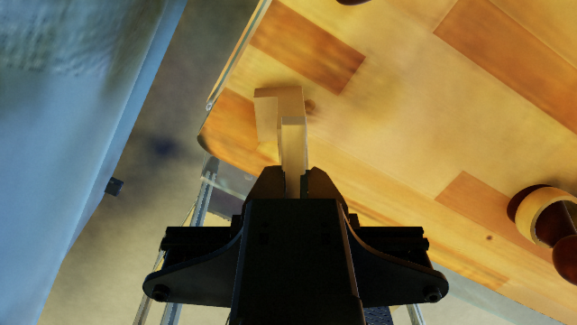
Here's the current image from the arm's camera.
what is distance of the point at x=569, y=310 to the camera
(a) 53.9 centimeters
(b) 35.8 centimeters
(b) 35.8 centimeters
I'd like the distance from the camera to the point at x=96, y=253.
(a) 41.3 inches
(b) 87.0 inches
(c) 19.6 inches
(a) 41.3 inches
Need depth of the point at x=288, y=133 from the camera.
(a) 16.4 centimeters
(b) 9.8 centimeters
(a) 16.4 centimeters
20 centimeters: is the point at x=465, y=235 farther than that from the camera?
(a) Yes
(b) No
(a) Yes
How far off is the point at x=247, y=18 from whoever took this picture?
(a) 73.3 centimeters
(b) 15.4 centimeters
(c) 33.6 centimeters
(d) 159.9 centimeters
(a) 73.3 centimeters
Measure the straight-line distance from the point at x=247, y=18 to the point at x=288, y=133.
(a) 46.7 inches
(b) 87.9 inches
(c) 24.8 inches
(c) 24.8 inches
